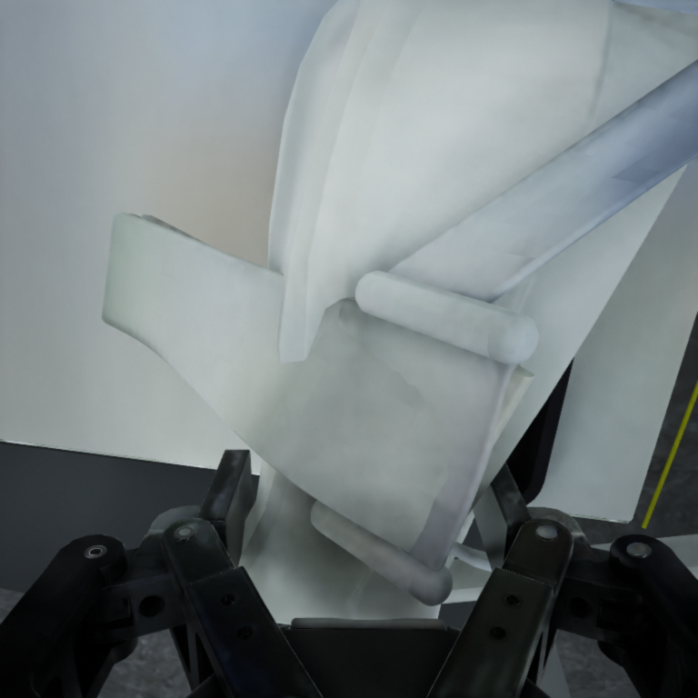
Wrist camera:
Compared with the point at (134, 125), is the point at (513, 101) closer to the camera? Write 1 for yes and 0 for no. 1
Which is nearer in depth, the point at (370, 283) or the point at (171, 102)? the point at (370, 283)
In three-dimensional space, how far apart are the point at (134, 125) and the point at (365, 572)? 237 mm
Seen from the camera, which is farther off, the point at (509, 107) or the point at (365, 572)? the point at (365, 572)
